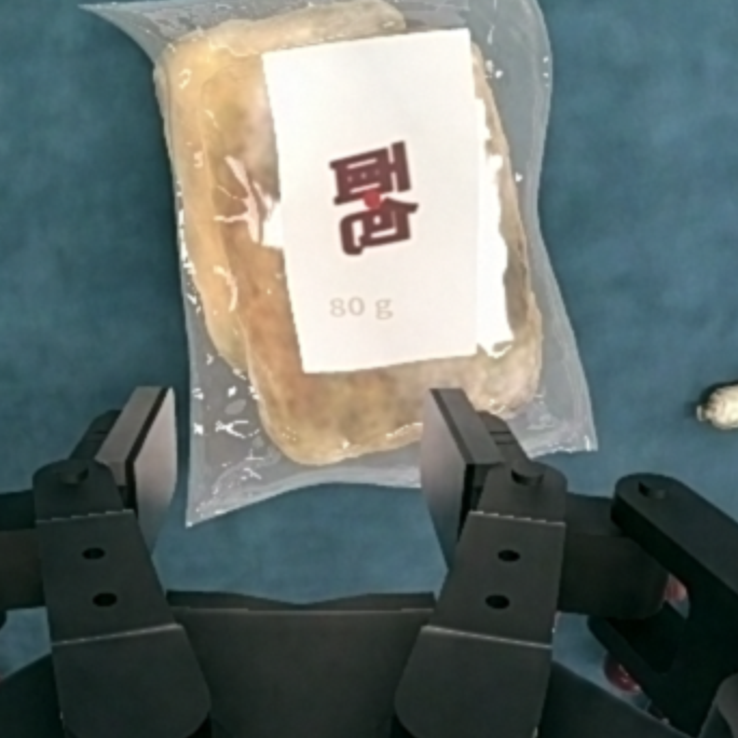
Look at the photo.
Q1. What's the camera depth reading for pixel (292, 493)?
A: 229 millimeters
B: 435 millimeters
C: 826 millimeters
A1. A: 229 millimeters

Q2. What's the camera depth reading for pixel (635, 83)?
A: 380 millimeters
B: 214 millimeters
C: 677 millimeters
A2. B: 214 millimeters

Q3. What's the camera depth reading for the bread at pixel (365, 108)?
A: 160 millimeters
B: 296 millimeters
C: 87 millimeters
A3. A: 160 millimeters

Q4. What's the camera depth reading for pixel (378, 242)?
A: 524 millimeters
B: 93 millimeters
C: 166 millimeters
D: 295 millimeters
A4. C: 166 millimeters

